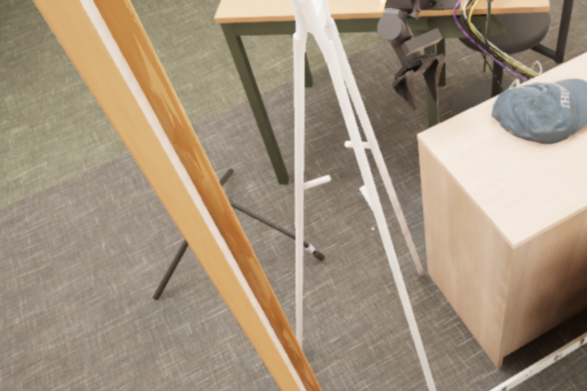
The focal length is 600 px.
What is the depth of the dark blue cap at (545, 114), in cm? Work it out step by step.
True size ≈ 15.7 cm
Endpoints: (542, 82), (549, 144)
Size in the image = √((549 - 542)² + (144 - 82)²) = 62 px
Distance = focal length × true size / size in the image = 600 × 15.7 / 62 = 151.9 cm
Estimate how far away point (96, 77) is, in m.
0.347
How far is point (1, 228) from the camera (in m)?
2.398
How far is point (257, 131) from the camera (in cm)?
256.4
